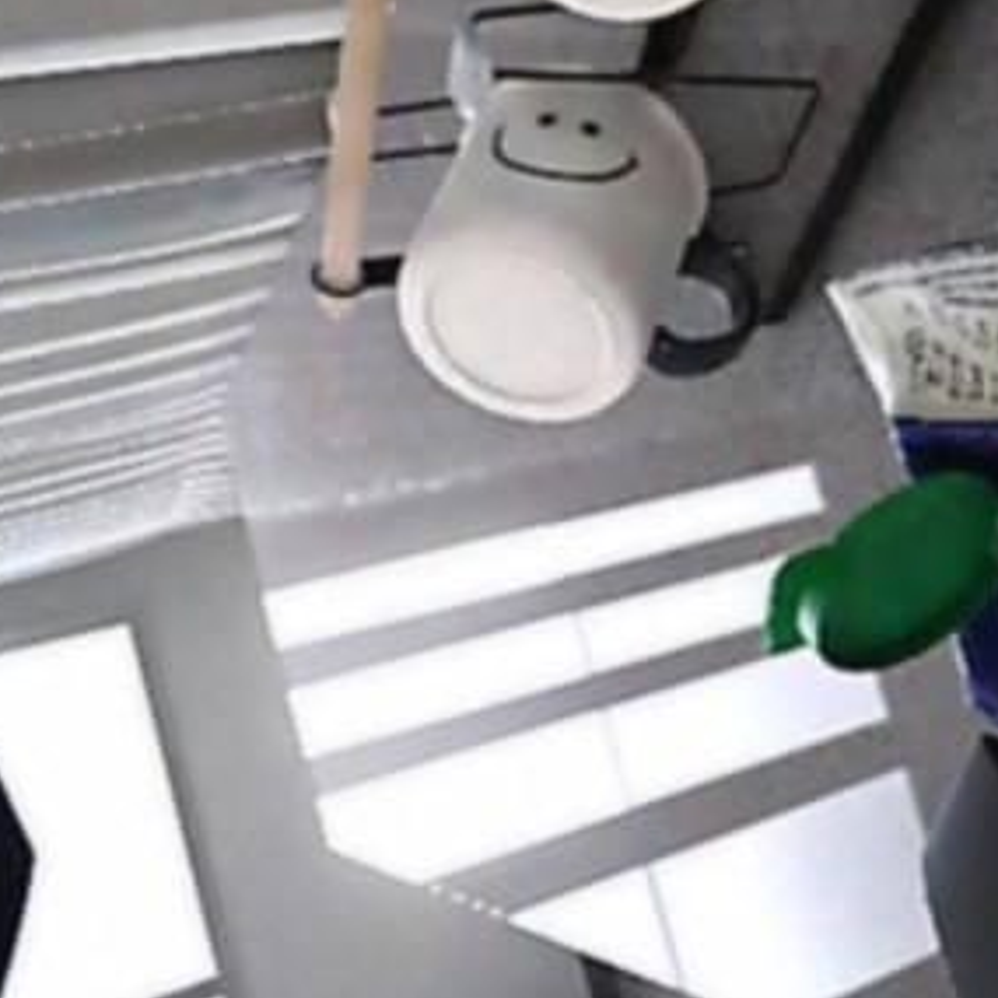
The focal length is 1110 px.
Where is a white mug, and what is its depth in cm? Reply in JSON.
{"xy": [562, 197], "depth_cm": 34.3}
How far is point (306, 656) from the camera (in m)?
1.461
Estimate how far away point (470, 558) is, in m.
0.840
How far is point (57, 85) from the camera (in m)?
0.733
